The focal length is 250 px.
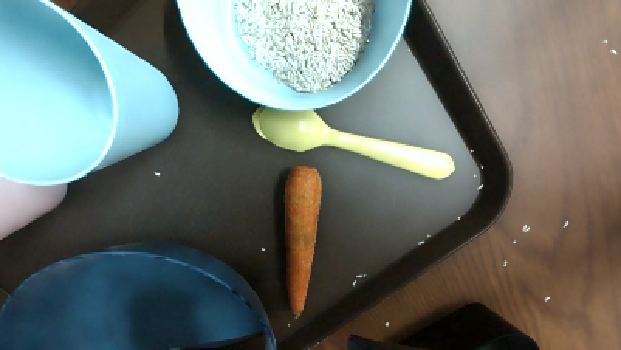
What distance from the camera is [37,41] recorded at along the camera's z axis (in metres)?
0.124

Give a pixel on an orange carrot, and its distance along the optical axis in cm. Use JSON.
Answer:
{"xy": [301, 205], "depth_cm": 17.6}

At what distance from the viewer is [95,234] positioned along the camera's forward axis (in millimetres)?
197

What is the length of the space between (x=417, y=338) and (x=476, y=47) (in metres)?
0.257

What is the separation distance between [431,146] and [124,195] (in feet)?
0.808

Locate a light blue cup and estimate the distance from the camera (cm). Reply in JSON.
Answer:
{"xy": [28, 87], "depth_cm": 13.2}

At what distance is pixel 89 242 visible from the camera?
0.198 meters

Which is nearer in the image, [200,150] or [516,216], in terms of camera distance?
[200,150]

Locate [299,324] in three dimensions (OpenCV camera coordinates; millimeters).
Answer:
(-11, 144, 228)

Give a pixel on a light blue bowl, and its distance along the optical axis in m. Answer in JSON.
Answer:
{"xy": [222, 44], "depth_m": 0.163}

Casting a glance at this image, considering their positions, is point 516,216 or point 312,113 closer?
point 312,113

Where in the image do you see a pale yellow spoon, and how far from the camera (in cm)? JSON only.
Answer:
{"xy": [302, 138], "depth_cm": 18.4}

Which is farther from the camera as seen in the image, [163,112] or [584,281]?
[584,281]

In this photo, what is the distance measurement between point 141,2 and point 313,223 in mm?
188

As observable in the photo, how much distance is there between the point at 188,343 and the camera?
0.221 metres

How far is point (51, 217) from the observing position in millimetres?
192

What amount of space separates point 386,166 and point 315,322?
0.158 m

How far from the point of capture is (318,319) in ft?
0.738

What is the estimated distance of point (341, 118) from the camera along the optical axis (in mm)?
192

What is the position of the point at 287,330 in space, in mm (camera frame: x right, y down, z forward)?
(-22, 150, 229)

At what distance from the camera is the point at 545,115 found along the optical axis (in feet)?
0.680
